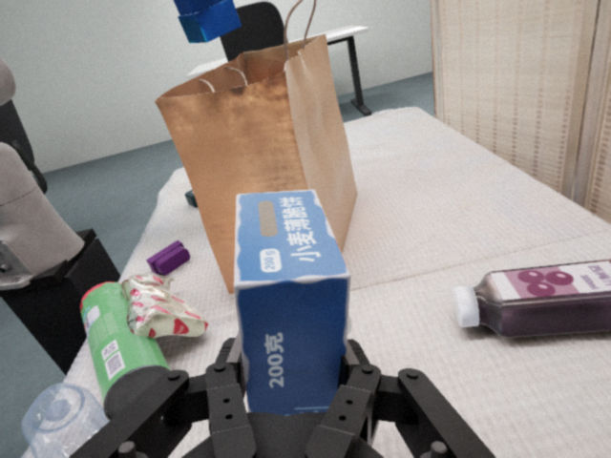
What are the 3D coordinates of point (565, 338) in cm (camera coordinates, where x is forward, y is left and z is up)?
(37.2, -25.1, -10.6)

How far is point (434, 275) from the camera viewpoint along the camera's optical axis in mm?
491

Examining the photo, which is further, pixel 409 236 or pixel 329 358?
pixel 409 236

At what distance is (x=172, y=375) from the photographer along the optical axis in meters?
0.161

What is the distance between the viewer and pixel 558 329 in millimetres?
367

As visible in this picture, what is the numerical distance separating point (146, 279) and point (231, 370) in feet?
1.297

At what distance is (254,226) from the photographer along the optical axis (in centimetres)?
19.7

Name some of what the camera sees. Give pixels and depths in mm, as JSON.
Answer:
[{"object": "purple toy block", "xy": [175, 253], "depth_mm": 641}, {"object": "dark purple bottle", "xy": [578, 291], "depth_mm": 359}]

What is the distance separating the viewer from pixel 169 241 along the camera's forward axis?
0.738 m

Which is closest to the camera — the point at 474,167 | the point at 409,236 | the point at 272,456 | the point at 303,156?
the point at 272,456

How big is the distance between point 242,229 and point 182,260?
492 mm

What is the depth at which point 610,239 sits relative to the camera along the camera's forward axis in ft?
1.547

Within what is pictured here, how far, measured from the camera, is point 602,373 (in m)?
0.335

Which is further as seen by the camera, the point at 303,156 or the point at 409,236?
the point at 409,236

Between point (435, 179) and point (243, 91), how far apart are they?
0.436 meters

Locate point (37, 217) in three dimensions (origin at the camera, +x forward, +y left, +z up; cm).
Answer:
(70.2, 48.8, 2.2)

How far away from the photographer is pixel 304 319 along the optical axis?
0.167 metres

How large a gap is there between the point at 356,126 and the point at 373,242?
1.945 feet
